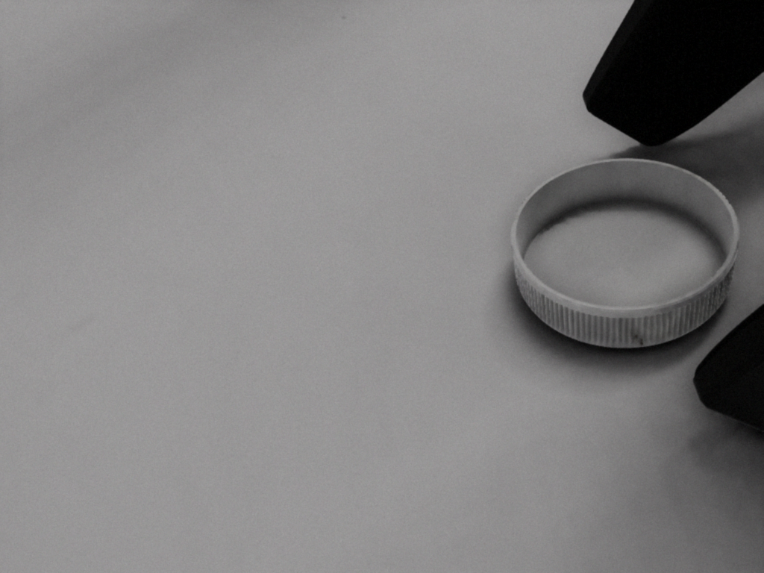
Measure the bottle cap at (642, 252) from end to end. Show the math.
Real span ≈ 3.8 cm
Edge pixels: (512, 252), (736, 252)
Apparent span = 736 − 512 = 224 px
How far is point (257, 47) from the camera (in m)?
0.249
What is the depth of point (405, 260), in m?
0.178
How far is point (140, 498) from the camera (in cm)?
15.0
